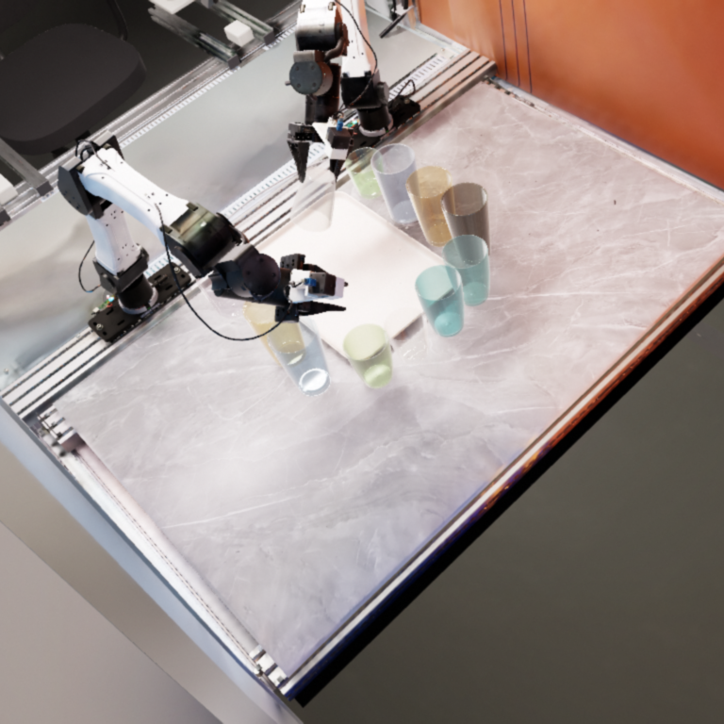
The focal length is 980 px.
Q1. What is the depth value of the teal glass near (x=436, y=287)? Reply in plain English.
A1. Seen from the camera, the teal glass near (x=436, y=287) lies at a depth of 5.6 feet.

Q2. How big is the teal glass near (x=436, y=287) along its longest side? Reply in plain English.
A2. The estimated length of the teal glass near (x=436, y=287) is 0.4 feet.

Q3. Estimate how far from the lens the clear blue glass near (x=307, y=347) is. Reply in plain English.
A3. The distance between the lens and the clear blue glass near (x=307, y=347) is 5.1 feet.

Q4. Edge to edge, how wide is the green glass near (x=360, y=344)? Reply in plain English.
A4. The green glass near (x=360, y=344) has a width of 0.2 feet.

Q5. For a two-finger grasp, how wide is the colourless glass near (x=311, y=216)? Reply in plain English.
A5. The colourless glass near (x=311, y=216) has a width of 0.2 feet.

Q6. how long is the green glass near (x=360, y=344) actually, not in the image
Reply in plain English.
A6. The estimated length of the green glass near (x=360, y=344) is 0.4 feet.

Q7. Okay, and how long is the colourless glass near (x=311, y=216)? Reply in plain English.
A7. The span of the colourless glass near (x=311, y=216) along its longest direction is 0.4 feet.

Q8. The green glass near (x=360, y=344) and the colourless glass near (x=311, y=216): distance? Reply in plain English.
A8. The distance of the green glass near (x=360, y=344) from the colourless glass near (x=311, y=216) is about 0.9 feet.

